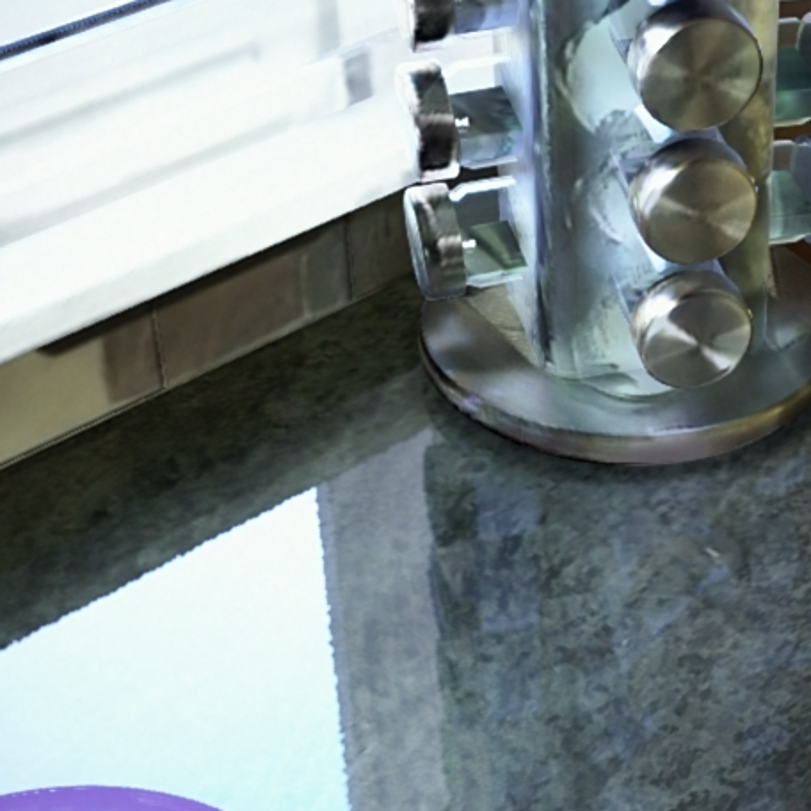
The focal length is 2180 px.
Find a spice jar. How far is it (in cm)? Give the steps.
Position in the image: (445, 123)
Opposite edges: (452, 60), (470, 168)
Span in pixels = √((470 - 452)² + (168 - 60)²) = 109 px
Physical span ≈ 4.3 cm
Distance from the camera = focal length · physical span / span in pixels = 2180 · 4.3 / 109 = 86.0 cm
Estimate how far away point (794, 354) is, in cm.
91.6
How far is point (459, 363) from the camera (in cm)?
91.0
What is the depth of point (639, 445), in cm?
87.4
